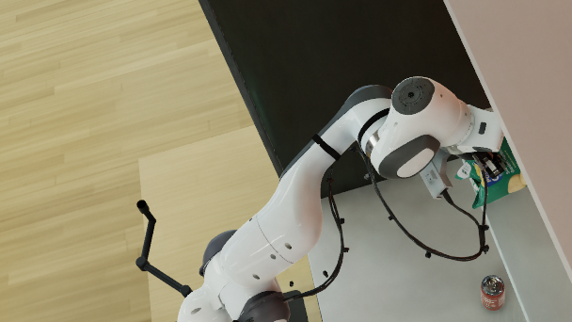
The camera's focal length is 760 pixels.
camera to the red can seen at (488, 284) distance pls 1.85 metres
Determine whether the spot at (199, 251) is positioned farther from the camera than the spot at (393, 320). yes
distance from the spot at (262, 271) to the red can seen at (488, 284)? 0.78 metres
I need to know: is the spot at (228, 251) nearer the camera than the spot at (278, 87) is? yes
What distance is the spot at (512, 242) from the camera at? 1.46 metres
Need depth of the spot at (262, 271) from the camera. 1.30 metres
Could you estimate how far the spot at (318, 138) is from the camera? 1.33 metres
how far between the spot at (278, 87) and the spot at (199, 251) 1.58 metres
